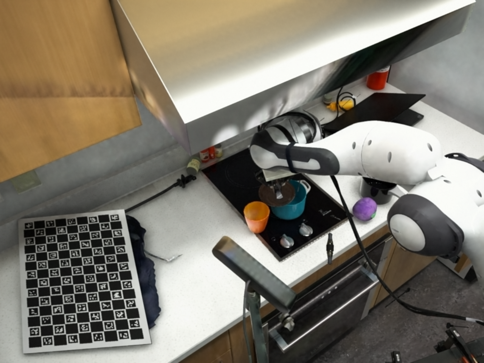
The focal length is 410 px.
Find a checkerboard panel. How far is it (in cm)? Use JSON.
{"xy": [89, 274], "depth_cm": 113.1}
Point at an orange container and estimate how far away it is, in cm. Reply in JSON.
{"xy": [260, 209], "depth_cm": 128.8}
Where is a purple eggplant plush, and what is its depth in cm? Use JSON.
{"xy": [364, 211], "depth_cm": 126.1}
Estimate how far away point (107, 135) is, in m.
0.865
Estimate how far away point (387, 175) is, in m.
0.722
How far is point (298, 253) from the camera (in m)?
1.229
